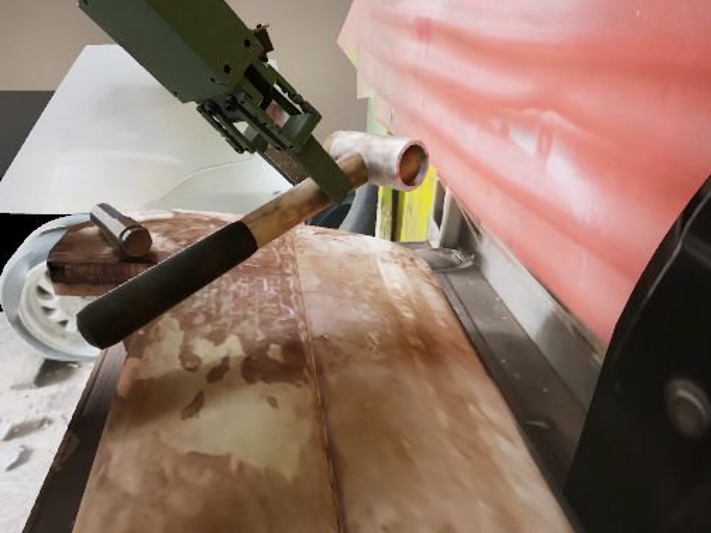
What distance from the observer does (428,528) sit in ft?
0.966

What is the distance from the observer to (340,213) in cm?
212.0

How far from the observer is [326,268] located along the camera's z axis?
53.7 centimetres

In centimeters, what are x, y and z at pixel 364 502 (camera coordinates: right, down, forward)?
(0.5, 14.7, 29.7)

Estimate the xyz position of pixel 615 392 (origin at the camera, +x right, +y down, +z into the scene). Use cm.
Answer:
(20.7, 10.0, 38.7)

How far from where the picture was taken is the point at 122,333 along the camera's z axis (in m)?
0.320

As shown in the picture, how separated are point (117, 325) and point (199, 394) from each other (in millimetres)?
77

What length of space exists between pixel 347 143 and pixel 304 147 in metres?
0.087

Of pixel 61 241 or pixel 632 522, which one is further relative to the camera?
pixel 61 241

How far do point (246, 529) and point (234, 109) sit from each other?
0.272 m

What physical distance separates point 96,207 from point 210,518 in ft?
1.297

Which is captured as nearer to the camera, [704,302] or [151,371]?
[704,302]

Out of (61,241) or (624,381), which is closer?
(624,381)

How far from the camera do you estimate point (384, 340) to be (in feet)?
1.475

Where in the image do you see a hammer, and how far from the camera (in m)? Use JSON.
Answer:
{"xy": [114, 313], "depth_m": 0.314}

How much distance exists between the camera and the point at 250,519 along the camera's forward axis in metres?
0.272

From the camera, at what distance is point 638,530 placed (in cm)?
36.4

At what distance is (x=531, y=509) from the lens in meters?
0.337
